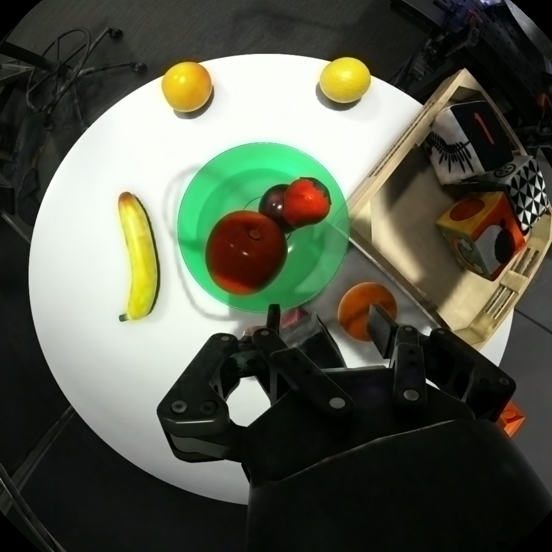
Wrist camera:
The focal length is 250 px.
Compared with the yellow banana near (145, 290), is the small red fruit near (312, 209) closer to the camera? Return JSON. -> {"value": true}
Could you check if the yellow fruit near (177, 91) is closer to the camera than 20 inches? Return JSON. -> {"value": true}
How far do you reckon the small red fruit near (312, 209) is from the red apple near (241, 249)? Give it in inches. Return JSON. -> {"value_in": 2.6}
